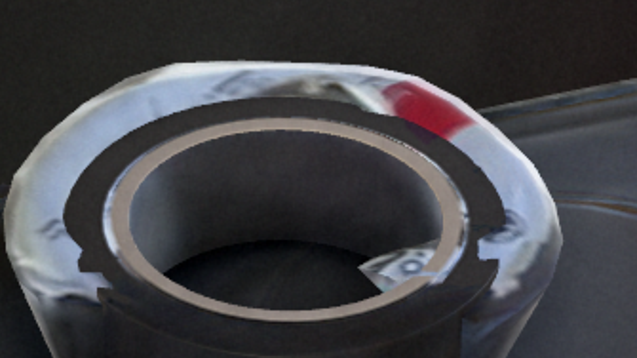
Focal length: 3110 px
Tell me how far into the scene pixel (160, 183) sits, measured from the camera. approx. 0.377 m
distance camera pixel (170, 179) approx. 0.379 m
Find which of pixel (502, 92) and pixel (263, 111) lies farther from the camera. pixel (502, 92)
Calculate the distance from pixel (502, 92) to pixel (170, 179). approx. 0.372 m
Distance of pixel (77, 136) relative to pixel (478, 328)? approx. 0.060 m
How far back from the lens is pixel (46, 328)? approx. 0.361 m
Tell me the distance from the viewpoint to pixel (77, 136). approx. 0.383 m
